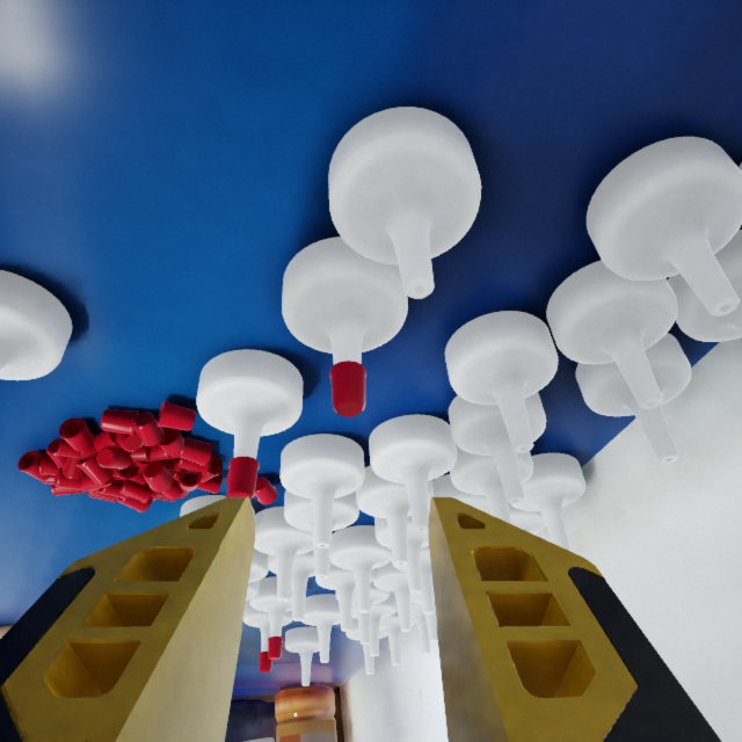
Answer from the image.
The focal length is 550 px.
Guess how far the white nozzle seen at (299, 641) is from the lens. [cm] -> About 40.2 cm
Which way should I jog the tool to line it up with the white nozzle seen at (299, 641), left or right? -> Left
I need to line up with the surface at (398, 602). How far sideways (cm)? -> Right 2.2 cm
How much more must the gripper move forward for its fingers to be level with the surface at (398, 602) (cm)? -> About 8.0 cm
